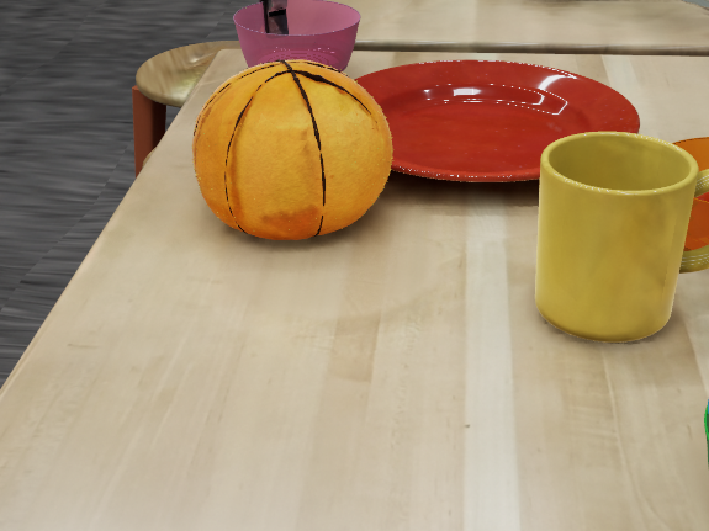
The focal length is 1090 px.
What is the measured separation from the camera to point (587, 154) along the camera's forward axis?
66.7 cm

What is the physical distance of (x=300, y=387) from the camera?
23.97 inches

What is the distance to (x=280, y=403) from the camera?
59.6 cm

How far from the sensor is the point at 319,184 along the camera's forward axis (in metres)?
0.717

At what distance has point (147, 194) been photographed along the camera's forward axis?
0.829 metres

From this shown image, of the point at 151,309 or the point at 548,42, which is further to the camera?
the point at 548,42

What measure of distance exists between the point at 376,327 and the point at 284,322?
0.187 feet

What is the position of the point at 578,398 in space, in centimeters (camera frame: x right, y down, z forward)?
(12.2, 7.3, 59.7)

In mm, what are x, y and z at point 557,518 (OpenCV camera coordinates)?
(96, 119, 516)

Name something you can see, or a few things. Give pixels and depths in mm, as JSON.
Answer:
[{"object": "yellow cup", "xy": [631, 195], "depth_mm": 590}, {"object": "orange ball", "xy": [281, 121], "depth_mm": 711}]

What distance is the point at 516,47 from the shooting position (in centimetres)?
113.3

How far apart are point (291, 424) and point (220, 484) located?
0.191ft

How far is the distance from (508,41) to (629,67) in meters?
0.136

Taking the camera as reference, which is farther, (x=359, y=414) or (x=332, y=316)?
(x=332, y=316)

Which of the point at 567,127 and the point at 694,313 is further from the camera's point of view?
the point at 567,127

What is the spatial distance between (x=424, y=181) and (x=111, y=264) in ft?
0.827

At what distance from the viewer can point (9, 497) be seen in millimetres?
531

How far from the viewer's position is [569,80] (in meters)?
0.964
